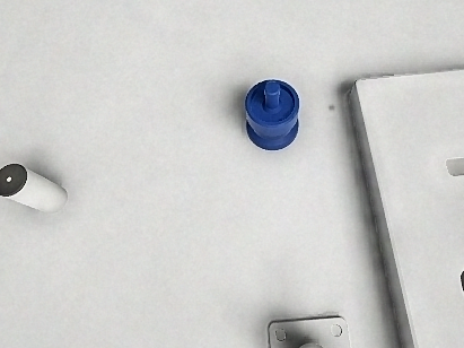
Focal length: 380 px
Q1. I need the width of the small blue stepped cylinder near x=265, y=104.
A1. 1.3 cm

